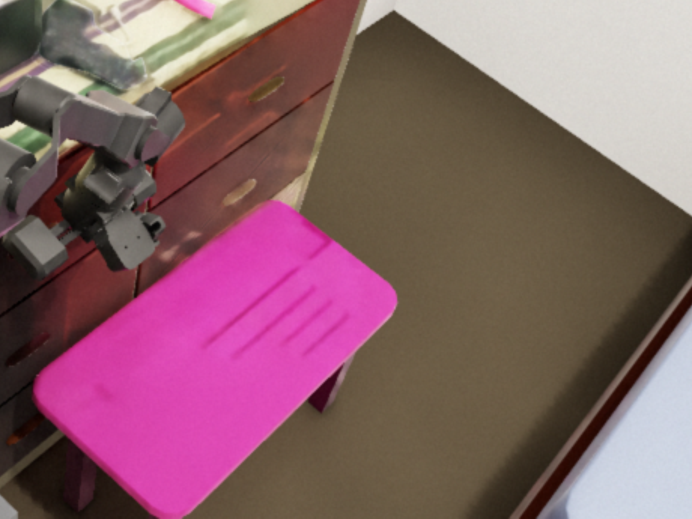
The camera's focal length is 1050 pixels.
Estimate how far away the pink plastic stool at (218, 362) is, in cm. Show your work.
Real size ≈ 60.5 cm
Opposite edges: (64, 480), (356, 257)
Size in the image = √((356 − 64)² + (480 − 257)²) = 367 px
Distance = focal length × real size / size in the image = 1050 × 60.5 / 367 = 173.1 cm
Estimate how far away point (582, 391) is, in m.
2.180
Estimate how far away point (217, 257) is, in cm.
174.0
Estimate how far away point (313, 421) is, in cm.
199.7
